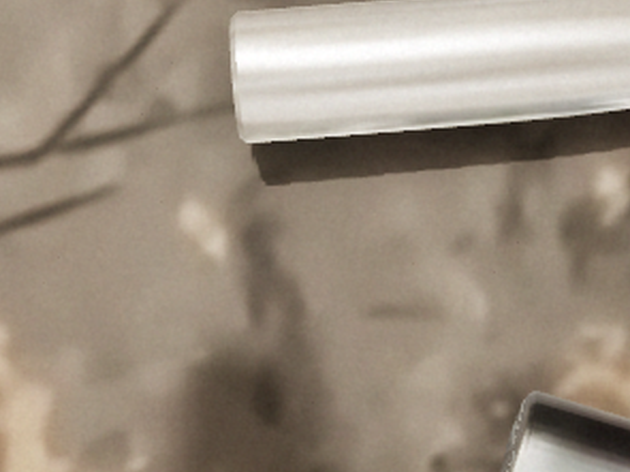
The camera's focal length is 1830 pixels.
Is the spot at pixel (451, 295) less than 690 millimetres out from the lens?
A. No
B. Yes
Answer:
B. Yes
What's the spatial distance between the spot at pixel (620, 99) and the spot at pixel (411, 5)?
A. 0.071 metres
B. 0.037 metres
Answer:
B. 0.037 metres
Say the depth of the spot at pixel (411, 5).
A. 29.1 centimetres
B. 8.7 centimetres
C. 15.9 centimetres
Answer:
A. 29.1 centimetres
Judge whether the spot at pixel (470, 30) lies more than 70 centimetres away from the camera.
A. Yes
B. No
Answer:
B. No
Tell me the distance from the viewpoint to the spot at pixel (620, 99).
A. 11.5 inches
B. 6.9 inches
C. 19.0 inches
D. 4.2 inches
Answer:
A. 11.5 inches
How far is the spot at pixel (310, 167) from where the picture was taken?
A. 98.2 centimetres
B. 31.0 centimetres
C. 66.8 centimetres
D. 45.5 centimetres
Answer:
B. 31.0 centimetres
